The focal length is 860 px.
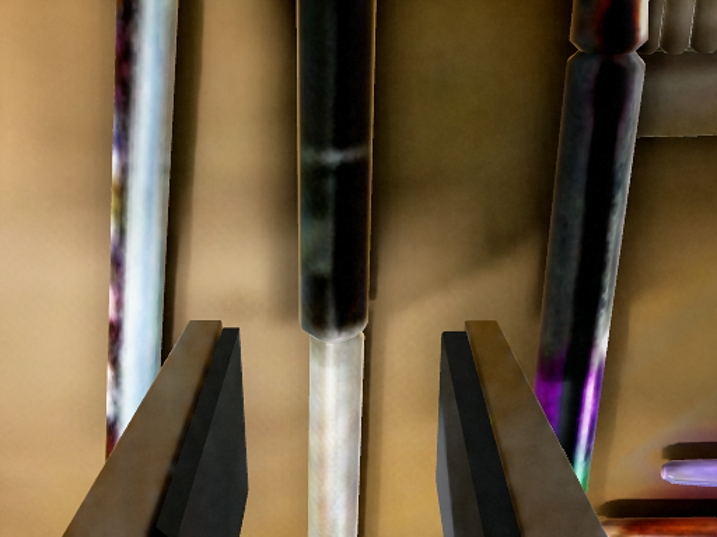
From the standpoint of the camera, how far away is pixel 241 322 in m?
0.141

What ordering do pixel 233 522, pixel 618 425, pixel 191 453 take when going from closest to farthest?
pixel 191 453
pixel 233 522
pixel 618 425

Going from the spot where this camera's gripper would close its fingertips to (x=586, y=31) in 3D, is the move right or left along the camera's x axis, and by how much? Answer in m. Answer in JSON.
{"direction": "right", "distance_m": 0.031}

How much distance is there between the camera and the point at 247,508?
0.508 feet

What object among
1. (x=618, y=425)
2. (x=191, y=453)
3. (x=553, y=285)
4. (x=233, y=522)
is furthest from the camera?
(x=618, y=425)

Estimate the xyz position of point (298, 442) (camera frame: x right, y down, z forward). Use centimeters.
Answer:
(-1.0, 3.0, 15.0)

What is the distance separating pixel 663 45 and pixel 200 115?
6.7 centimetres

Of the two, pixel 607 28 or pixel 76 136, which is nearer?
pixel 607 28

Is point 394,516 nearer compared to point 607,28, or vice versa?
point 607,28

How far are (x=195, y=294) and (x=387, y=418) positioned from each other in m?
0.039

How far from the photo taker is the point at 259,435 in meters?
0.149

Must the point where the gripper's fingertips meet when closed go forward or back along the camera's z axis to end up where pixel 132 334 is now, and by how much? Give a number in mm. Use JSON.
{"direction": "forward", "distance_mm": 21}

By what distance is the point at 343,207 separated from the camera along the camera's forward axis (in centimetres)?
12.3

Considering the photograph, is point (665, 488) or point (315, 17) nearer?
point (315, 17)

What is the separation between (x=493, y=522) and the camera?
72 mm

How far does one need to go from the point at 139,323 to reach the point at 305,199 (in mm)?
33

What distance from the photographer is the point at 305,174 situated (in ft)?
0.402

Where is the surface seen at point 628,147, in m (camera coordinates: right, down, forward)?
(0.036, -0.016, 0.116)

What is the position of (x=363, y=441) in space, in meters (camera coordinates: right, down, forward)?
(0.001, 0.030, 0.150)

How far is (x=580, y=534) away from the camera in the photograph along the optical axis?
2.74 inches

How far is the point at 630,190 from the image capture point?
0.437 ft

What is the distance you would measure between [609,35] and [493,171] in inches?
1.14

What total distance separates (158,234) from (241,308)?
0.78 inches

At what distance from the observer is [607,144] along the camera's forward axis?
0.377 feet

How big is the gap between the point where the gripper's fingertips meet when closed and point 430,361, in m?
0.035

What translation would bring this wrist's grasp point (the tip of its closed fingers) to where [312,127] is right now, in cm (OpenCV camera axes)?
(-0.4, -3.7, 0.7)
